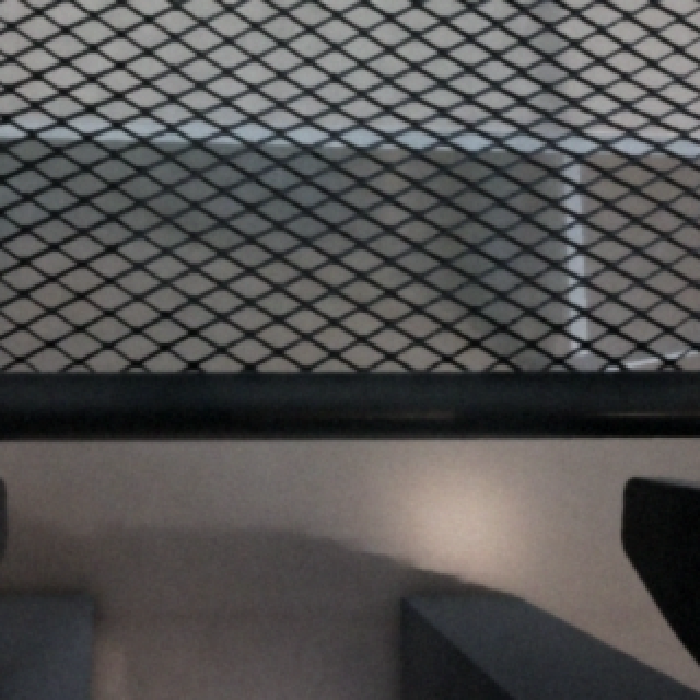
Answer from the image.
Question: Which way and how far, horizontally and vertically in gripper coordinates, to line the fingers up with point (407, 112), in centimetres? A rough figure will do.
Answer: right: 3 centimetres and up: 7 centimetres

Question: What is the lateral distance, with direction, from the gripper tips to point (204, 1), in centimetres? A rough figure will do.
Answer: left: 2 centimetres

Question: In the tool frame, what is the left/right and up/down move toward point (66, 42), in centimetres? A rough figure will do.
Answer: left: 6 centimetres and up: 9 centimetres

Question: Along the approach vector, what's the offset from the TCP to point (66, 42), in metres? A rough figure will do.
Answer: 0.09 metres

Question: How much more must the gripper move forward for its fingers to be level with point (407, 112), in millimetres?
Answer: 94 millimetres

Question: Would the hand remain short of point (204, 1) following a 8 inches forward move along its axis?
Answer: no

